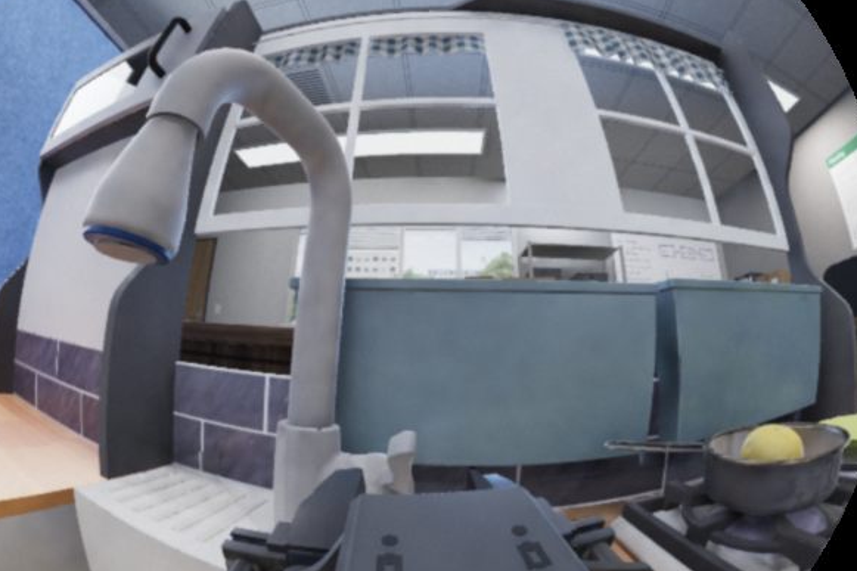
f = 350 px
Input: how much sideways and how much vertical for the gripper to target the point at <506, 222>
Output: 3.1 in to the right, 5.2 in up.
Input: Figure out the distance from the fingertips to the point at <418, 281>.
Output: About 5.0 in.
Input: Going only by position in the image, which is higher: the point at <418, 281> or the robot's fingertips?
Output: The point at <418, 281>.
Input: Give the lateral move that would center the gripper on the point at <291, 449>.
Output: 2.4 in to the left.
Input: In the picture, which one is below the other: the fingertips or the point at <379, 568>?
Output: The point at <379, 568>.
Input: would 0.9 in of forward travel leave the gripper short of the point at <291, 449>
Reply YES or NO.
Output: YES.
